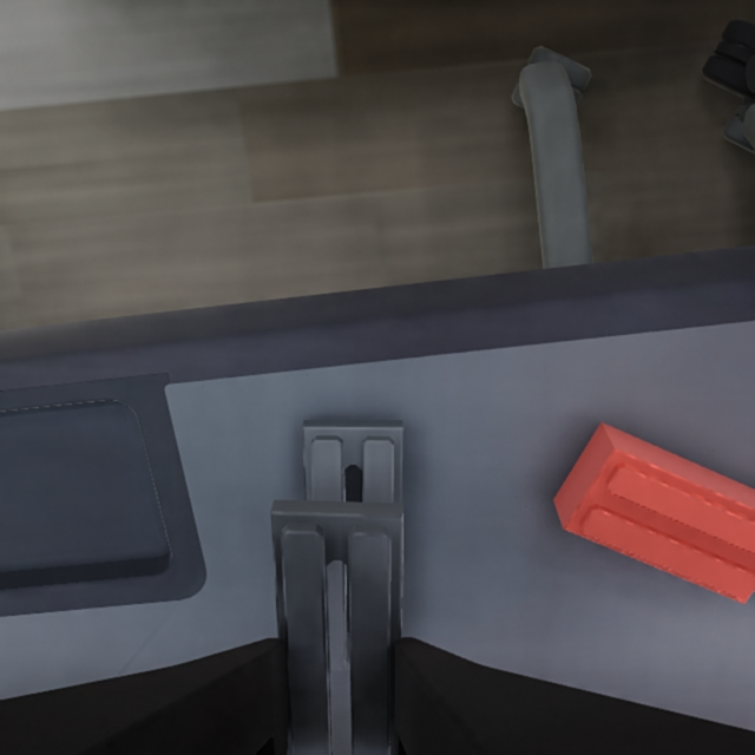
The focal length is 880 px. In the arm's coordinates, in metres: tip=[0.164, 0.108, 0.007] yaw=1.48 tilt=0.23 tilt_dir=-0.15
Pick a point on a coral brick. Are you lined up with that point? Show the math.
Coral brick: pixel (709, 512)
Going straight down, the gripper lands at: (352, 537)
Gap right in the picture ~ 0.055 m
Gap up in the picture ~ 0.012 m
Picture right, in the arm's axes = (cos(yaw), sin(yaw)) = (cos(1.48), sin(1.48)) = (0.091, 0.996)
Picture up, in the arm's axes = (-sin(yaw), cos(yaw)) = (-0.996, 0.091)
Move = gap right * picture right + gap up * picture up = 0.055 * (0.091, 0.996) + 0.012 * (-0.996, 0.091) = (-0.007, 0.056) m
Goal = tip + move = (0.164, 0.108) + (-0.007, 0.056) = (0.157, 0.164) m
Distance to move = sqrt((-0.007)**2 + 0.056**2) = 0.056 m
Lined up (within 0.02 m)? 0.056 >= 0.02, so no
